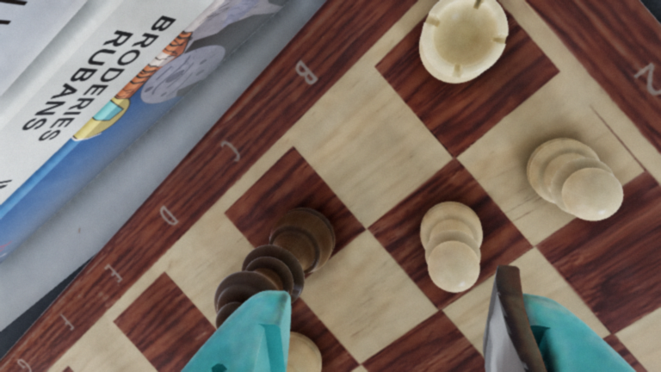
Operator: Range to the white pawn near (x=443, y=222)?
(A) 0.33 metres (B) 0.11 metres (C) 0.19 metres (D) 0.06 metres
Robot: B
Operator: Can you tell how far the white rook near (x=463, y=52) is from the camera?
(A) 0.04 metres (B) 0.02 metres (C) 0.16 metres (D) 0.08 metres
Robot: D
Operator: Does pixel (x=66, y=120) or pixel (x=216, y=345) sit farther from the camera?
(A) pixel (x=66, y=120) (B) pixel (x=216, y=345)
Robot: A
Operator: How far away does pixel (x=424, y=217) sit from the point where this was shot?
(A) 0.12 metres (B) 0.17 metres (C) 0.08 metres
Robot: A
Operator: Please tell me whether pixel (x=213, y=103) or pixel (x=557, y=63) is farther from the camera.
(A) pixel (x=213, y=103) (B) pixel (x=557, y=63)
Robot: A
Operator: how far between the white rook near (x=463, y=52) and pixel (x=216, y=345)
(A) 0.04 metres (B) 0.06 metres
Robot: B
